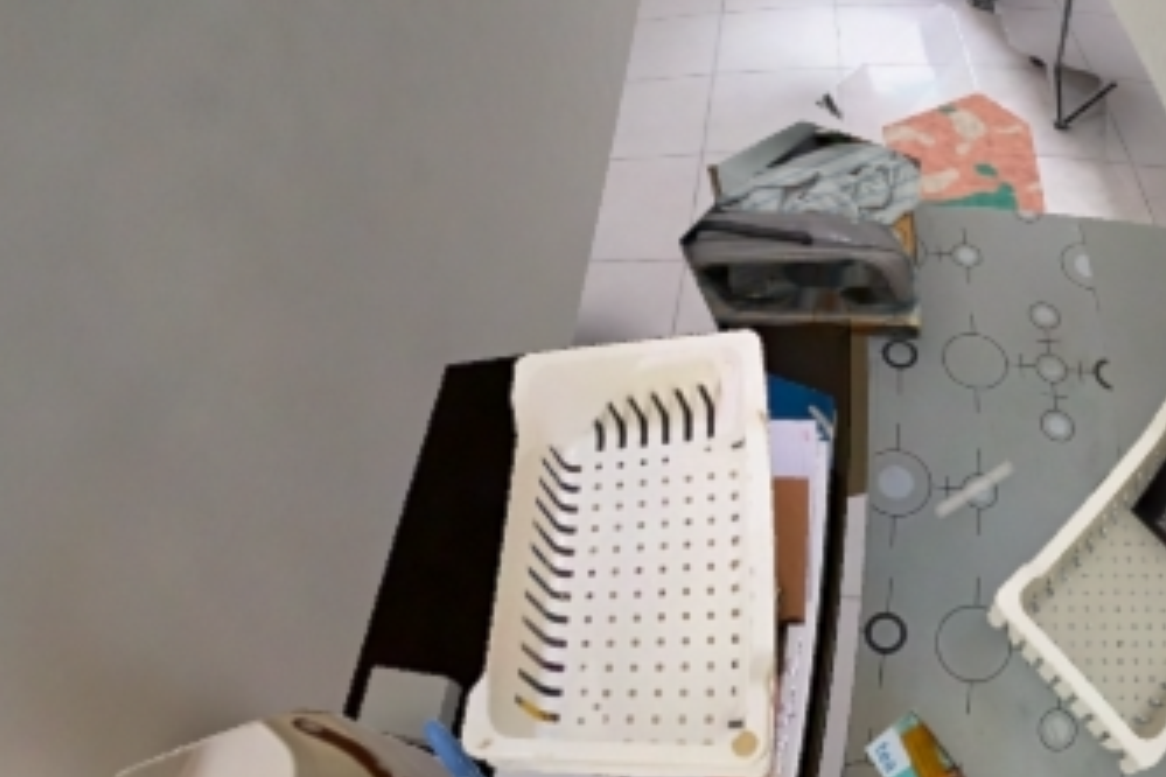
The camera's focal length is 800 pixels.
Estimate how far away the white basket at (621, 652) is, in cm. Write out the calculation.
True size ≈ 18.2 cm
Edge pixels: (504, 541), (773, 552)
Size in pixels = sqrt((773 - 504)^2 + (552 - 541)^2) = 269 px
Distance = focal length * true size / size in pixels = 800 * 18.2 / 269 = 54.1 cm
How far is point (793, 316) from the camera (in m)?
0.767
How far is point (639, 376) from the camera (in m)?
0.583
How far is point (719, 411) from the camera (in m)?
0.596
